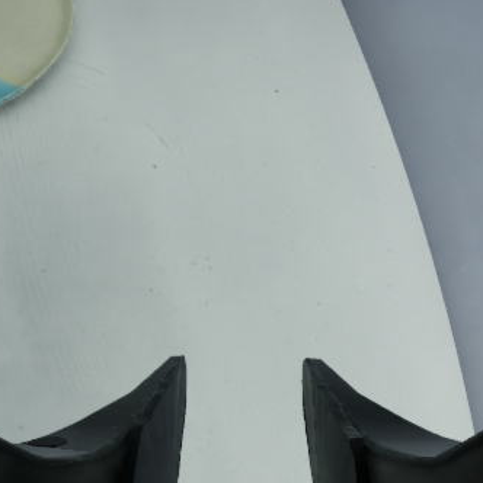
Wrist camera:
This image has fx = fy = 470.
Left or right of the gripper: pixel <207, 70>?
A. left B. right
A
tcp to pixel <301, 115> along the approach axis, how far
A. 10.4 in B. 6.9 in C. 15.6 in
C
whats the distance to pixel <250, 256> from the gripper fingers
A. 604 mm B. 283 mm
B
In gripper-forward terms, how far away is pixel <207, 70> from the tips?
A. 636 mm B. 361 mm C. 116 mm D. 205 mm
B
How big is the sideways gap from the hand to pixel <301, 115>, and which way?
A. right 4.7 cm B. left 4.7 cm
A
